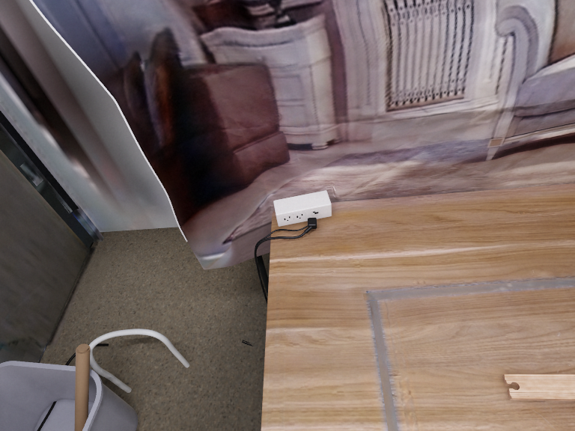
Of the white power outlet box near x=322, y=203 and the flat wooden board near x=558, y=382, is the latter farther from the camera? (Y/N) N
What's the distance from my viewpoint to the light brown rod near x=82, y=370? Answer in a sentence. The light brown rod near x=82, y=370 has a depth from the camera of 1.21 metres.
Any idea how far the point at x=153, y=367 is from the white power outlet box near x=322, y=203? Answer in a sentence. The point at x=153, y=367 and the white power outlet box near x=322, y=203 sit about 1.20 metres from each other.
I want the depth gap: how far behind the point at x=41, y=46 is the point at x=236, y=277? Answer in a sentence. Depth-wise, the point at x=236, y=277 exceeds the point at x=41, y=46 by 0.51 metres.
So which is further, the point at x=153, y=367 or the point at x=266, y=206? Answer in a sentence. Checking the point at x=153, y=367 against the point at x=266, y=206, the farther from the camera turns out to be the point at x=153, y=367.
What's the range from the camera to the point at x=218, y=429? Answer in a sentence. The camera is separated from the point at x=218, y=429 by 1.42 metres.
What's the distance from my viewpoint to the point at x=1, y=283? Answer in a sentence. In this image, the depth of the point at x=1, y=283 is roughly 1.52 metres.
